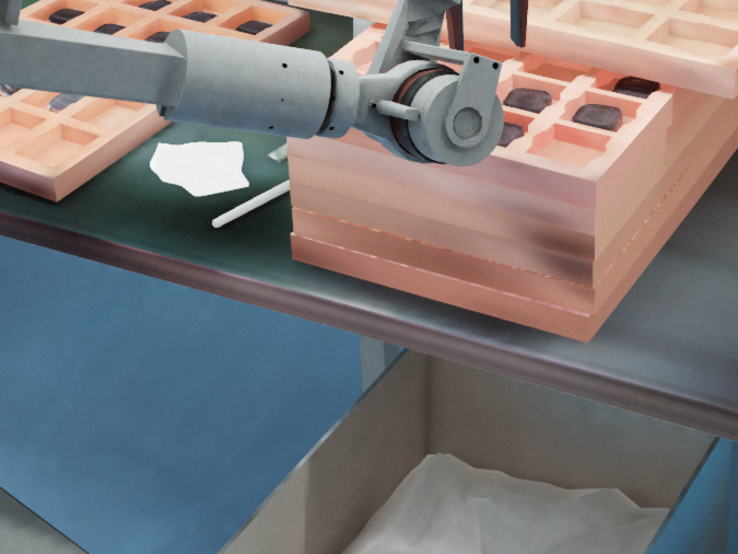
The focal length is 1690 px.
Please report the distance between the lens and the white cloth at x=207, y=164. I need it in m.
1.87 m.

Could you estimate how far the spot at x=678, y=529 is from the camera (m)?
1.66 m.

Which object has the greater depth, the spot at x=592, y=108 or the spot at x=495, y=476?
The spot at x=495, y=476.

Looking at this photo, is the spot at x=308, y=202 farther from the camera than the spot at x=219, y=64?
Yes.

